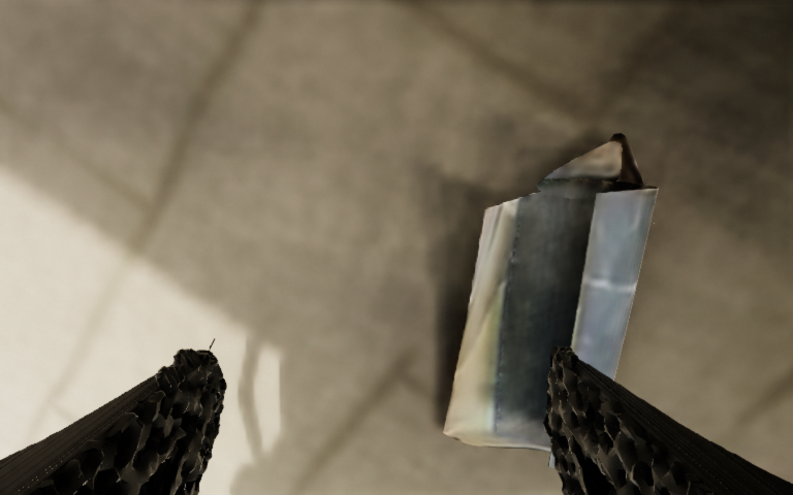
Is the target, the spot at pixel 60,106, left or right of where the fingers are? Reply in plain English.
Looks like left.
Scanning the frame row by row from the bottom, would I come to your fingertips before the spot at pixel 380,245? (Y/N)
Y.
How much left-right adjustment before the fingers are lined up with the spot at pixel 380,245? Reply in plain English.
Just about 2 millimeters to the left.
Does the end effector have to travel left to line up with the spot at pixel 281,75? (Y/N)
Y
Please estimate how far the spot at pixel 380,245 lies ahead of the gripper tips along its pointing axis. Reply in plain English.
Around 65 millimeters forward.
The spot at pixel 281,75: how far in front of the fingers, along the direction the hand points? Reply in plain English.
About 82 millimeters along the axis.
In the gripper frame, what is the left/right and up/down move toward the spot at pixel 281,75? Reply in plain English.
Move 34 millimeters to the left and 51 millimeters up.
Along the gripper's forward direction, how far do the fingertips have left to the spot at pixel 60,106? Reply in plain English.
Around 90 millimeters to go.
